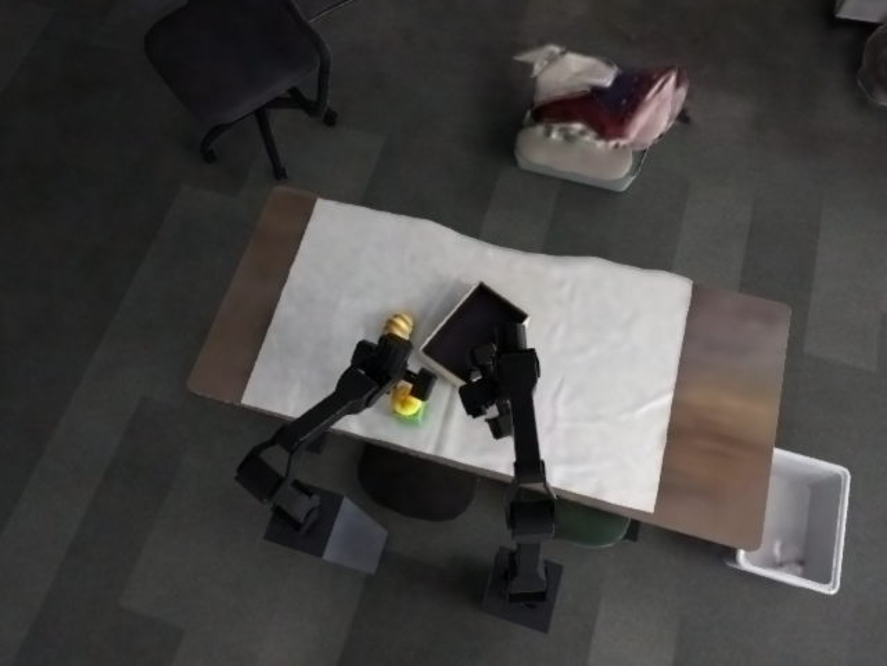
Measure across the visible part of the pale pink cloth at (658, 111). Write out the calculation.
Actual size: about 15.2 cm
Edge pixels: (641, 100), (673, 120)
Size in pixels = sqrt((673 - 641)^2 + (120 - 100)^2) = 38 px
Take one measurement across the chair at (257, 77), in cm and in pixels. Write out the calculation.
Actual size: about 53.1 cm
Edge pixels: (191, 114), (324, 41)
Size in pixels = sqrt((324 - 191)^2 + (114 - 41)^2) = 152 px
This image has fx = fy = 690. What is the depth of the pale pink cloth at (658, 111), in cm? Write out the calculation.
Distance = focal length * actual size / size in pixels = 690 * 15.2 / 38 = 276.0 cm
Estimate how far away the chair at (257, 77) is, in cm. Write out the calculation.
Distance = focal length * actual size / size in pixels = 690 * 53.1 / 152 = 241.0 cm
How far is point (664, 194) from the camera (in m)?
2.740
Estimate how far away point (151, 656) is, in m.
2.205
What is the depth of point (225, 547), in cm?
231.9
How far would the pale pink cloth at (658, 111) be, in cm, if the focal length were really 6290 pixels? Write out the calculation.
Distance = focal length * actual size / size in pixels = 6290 * 15.2 / 38 = 2516.0 cm
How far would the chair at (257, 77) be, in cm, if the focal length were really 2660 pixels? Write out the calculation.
Distance = focal length * actual size / size in pixels = 2660 * 53.1 / 152 = 929.2 cm
